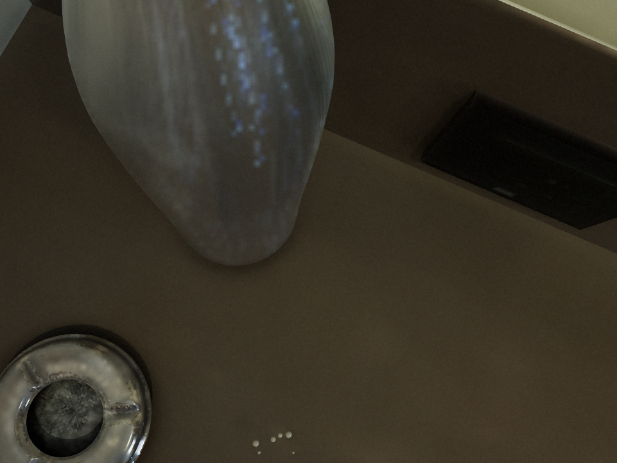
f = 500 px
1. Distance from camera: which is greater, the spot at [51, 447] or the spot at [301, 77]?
The spot at [51, 447]
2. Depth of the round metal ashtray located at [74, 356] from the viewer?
314 mm
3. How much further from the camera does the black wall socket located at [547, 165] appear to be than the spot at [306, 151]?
110 mm
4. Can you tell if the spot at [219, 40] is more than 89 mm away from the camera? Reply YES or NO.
YES
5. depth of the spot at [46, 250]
352 mm
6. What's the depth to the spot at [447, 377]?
359 mm
